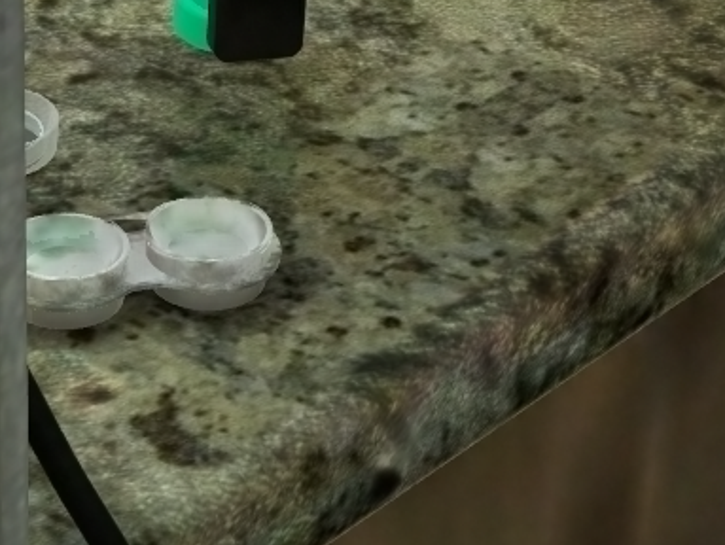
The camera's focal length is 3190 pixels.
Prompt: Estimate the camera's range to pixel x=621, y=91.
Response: Around 0.780 m.

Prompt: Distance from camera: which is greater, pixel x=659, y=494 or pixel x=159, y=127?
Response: Pixel x=659, y=494 is the more distant one.

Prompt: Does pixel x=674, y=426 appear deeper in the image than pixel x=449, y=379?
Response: yes

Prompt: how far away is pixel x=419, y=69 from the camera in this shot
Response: Close to 0.785 m.

